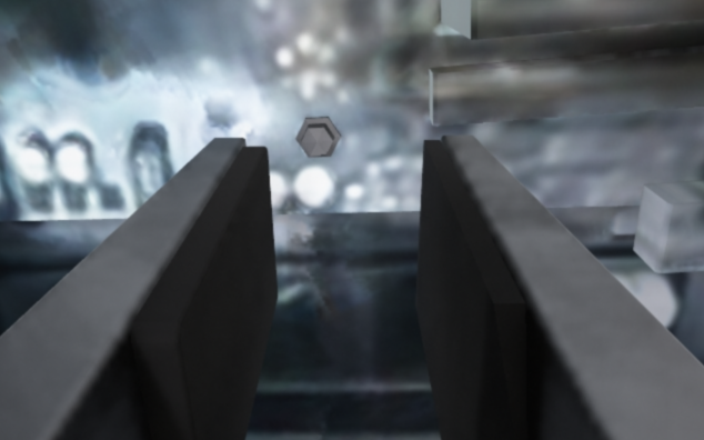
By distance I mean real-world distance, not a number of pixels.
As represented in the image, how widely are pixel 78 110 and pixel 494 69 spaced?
6.8 cm

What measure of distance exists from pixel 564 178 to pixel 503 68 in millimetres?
24

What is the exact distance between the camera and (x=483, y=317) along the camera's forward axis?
38mm

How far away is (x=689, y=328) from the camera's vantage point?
117 mm

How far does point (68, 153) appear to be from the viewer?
0.315 feet

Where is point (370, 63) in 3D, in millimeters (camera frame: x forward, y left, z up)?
(89, -3, 25)

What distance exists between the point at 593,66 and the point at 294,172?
49 millimetres

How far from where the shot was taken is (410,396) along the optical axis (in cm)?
12.6

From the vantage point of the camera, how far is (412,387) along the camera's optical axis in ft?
0.409

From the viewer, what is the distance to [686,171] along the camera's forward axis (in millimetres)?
95

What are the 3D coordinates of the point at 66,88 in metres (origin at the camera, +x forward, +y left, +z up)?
(0.092, 0.047, 0.022)

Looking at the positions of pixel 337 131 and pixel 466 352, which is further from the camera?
pixel 337 131

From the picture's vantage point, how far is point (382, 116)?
0.302 ft

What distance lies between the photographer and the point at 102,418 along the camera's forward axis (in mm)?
30

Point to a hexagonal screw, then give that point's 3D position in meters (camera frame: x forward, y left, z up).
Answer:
(321, 143), at (0.091, 0.005, 0.012)

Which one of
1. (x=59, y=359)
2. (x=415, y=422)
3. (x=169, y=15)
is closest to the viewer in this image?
(x=59, y=359)

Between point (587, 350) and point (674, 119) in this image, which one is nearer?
point (587, 350)
